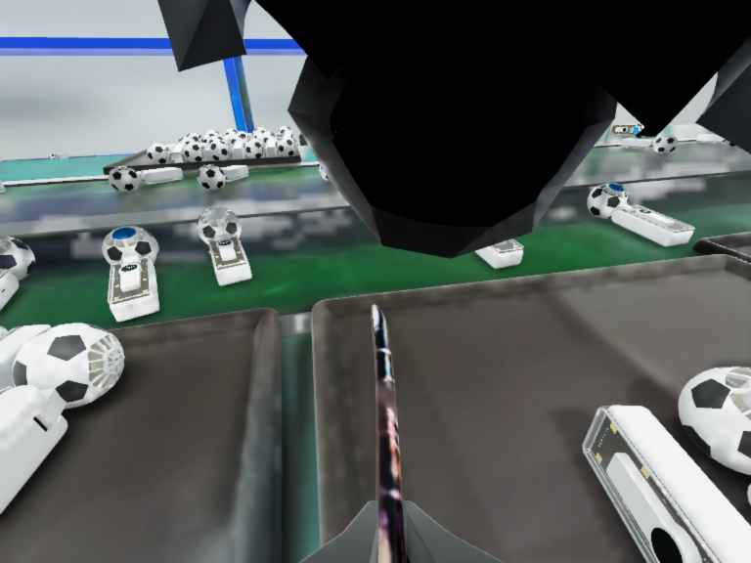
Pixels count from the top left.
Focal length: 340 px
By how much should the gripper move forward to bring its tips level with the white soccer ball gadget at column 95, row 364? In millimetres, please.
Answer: ~154 millimetres.
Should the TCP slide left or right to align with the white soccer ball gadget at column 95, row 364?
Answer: Left.
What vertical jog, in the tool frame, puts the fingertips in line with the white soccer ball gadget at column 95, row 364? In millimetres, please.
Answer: Up: 15 millimetres.
